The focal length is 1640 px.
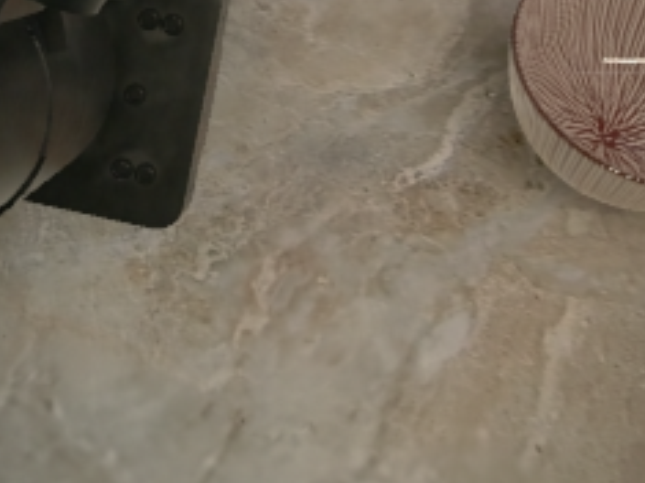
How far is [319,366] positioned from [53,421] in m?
0.10

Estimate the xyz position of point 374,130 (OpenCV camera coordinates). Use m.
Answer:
(0.021, -0.044, 0.649)

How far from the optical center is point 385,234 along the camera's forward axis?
2.047 ft

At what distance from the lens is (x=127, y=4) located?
40.0 centimetres

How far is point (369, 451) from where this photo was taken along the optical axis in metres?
0.57

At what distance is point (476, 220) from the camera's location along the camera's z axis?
637mm

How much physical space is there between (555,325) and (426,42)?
0.14 meters

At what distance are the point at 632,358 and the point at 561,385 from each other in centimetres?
3.3

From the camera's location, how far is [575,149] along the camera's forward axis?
0.59 m

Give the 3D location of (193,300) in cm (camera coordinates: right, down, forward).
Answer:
(-4.6, 2.1, 59.1)

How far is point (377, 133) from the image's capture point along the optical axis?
64.9 centimetres

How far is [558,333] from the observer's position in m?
0.62

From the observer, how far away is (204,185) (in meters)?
0.62

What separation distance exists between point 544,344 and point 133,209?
0.24 metres

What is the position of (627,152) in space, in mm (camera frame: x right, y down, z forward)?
(123, -36, 656)

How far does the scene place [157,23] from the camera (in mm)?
399

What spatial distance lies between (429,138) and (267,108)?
0.216 feet
